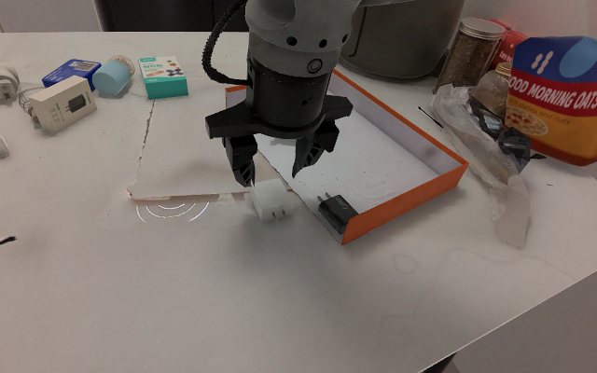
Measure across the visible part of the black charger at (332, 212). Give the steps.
Real size: about 3.5 cm
Opposite edges: (325, 220), (345, 200)
Size in the image = sqrt((345 - 325)^2 + (220 - 200)^2) = 28 px
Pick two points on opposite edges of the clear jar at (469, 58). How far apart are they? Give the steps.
Real size: about 7.9 cm
Opposite edges: (449, 50), (489, 66)
Size in the image = sqrt((489 - 449)^2 + (66 - 50)^2) = 43 px
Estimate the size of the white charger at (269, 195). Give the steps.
Real size: about 5.1 cm
Opposite edges: (263, 180), (279, 217)
Size in the image = sqrt((279 - 263)^2 + (217 - 180)^2) = 40 px
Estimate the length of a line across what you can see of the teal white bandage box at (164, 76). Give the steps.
Real size: about 6.7 cm
Opposite edges: (142, 79), (183, 74)
Size in the image = sqrt((183 - 142)^2 + (79 - 74)^2) = 41 px
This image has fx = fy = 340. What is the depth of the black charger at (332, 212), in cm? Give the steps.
Distance from the camera = focal length * real size / size in the image = 340 * 3.5 / 28 = 42.5 cm
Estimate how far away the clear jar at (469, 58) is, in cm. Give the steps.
Distance from the camera = focal length * real size / size in the image = 340 * 7.9 / 43 = 62.5 cm
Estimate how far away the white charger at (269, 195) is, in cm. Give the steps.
Distance from the camera = focal length * real size / size in the image = 340 * 5.1 / 40 = 43.3 cm
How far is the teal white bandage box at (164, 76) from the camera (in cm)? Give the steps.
Distance from the camera = focal length * real size / size in the image = 340 * 6.7 / 41 = 55.6 cm
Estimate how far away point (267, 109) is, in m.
0.293
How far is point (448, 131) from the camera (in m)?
0.603
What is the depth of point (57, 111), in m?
0.481
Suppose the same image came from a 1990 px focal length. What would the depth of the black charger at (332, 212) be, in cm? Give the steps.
Distance from the camera = focal length * real size / size in the image = 1990 * 3.5 / 28 = 248.8 cm
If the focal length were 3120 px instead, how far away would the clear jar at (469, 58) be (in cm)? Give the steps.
Distance from the camera = focal length * real size / size in the image = 3120 * 7.9 / 43 = 573.2 cm
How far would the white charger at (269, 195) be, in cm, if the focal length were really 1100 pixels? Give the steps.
Distance from the camera = focal length * real size / size in the image = 1100 * 5.1 / 40 = 140.2 cm
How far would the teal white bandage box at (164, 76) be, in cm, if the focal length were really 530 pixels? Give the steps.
Distance from the camera = focal length * real size / size in the image = 530 * 6.7 / 41 = 86.6 cm
